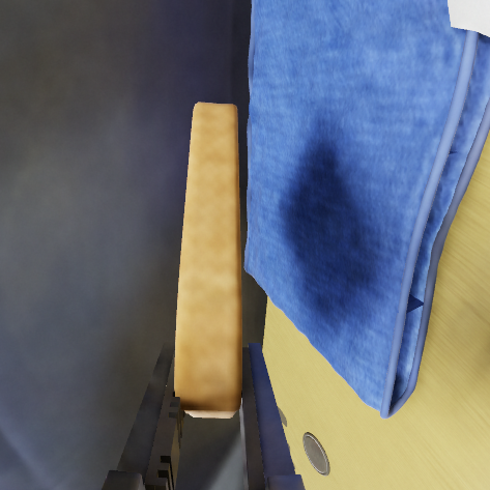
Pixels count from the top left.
Query: gripper aperture needed for the bread slice?
Result: 16 mm
Query: Which one is deeper in the image, the bread slice or the blue folded towel?
Result: the blue folded towel
